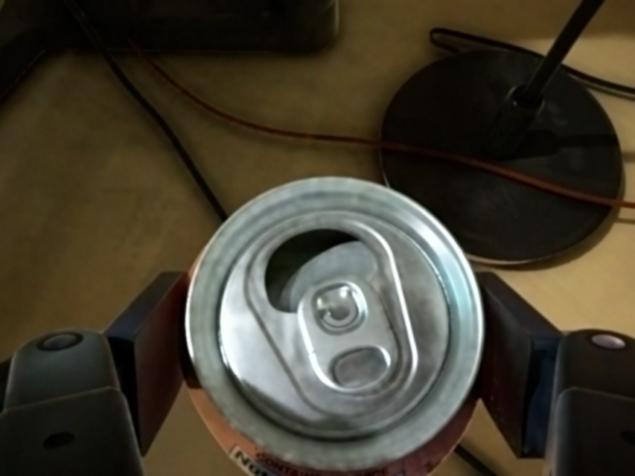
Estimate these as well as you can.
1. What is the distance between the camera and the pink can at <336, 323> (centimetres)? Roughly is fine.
Approximately 9 cm.
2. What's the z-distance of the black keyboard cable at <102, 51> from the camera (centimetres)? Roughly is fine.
Approximately 28 cm.
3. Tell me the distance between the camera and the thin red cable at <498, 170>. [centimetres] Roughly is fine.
Approximately 26 cm.
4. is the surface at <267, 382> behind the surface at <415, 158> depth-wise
No.
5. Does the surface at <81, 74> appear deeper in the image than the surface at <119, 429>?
Yes.
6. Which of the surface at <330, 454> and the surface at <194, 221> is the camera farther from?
The surface at <194, 221>.
